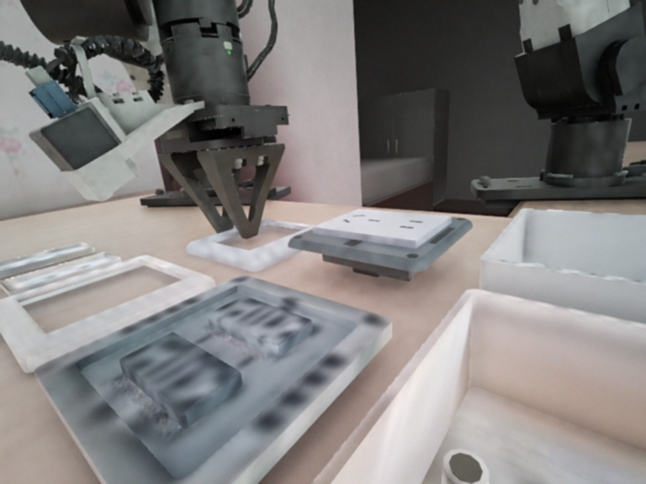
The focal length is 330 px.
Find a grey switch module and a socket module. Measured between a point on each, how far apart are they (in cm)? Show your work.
Grey switch module: at (215, 393), depth: about 8.4 cm
Socket module: at (388, 236), depth: about 16.1 cm
Difference in the image plane: about 7.3 cm
Depth difference = 16.1 - 8.4 = 7.7 cm
Straight-line distance = sqrt(difference in the image plane^2 + depth difference^2) = sqrt(7.3^2 + 7.7^2) = 10.6 cm
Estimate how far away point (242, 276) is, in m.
0.159
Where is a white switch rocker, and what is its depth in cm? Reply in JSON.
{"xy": [15, 268], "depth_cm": 23.9}
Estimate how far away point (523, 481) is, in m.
0.072
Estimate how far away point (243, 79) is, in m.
0.241
